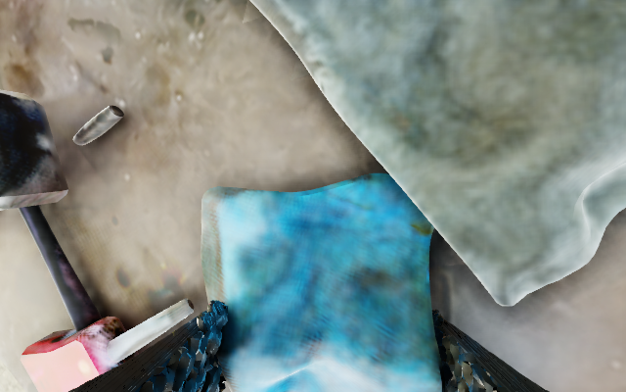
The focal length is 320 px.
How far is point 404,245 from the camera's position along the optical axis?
92 mm

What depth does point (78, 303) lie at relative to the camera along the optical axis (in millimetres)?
129

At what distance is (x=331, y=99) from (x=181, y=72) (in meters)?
0.062

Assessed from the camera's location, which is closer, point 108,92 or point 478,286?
point 478,286

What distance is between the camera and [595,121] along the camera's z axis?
2.01 inches

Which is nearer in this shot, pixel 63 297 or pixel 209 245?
pixel 209 245

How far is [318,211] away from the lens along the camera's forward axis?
0.311 ft

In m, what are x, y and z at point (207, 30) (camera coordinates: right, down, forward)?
(-0.036, -0.056, 0.108)

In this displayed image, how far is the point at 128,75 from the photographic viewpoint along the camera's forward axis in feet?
0.390

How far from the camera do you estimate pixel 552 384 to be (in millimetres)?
93

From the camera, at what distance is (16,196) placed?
0.095 metres

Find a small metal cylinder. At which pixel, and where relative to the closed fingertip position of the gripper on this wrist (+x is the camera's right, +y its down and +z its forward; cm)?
(102, 122), offset (-8.1, -6.4, 2.3)

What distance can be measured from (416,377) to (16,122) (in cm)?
13.4

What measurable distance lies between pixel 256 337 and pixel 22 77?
5.71 inches

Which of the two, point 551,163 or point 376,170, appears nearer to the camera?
point 551,163

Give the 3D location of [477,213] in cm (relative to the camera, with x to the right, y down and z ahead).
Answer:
(3.4, 0.4, 6.5)

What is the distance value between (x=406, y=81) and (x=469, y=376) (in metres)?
0.067

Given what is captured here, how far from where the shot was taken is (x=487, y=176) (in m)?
0.061
